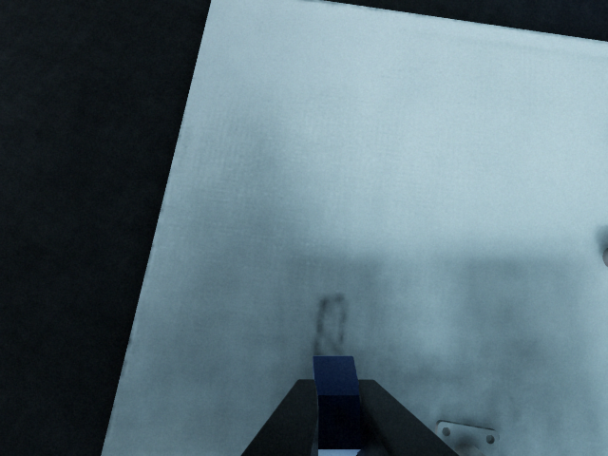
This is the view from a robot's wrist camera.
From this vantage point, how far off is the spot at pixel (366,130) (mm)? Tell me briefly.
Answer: The spot at pixel (366,130) appears at a camera distance of 136mm.
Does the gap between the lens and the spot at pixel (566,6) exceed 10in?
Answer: No
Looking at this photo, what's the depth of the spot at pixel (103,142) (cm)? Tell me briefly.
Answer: Relative to the camera, the spot at pixel (103,142) sits at a depth of 14.1cm.
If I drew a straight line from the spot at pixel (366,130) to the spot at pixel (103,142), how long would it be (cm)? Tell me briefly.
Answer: Going straight from the spot at pixel (366,130) to the spot at pixel (103,142) covers 9.0cm.
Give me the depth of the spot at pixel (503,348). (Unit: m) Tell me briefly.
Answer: From the viewpoint of this photo, the spot at pixel (503,348) is 0.122m away.
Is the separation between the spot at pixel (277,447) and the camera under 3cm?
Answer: No
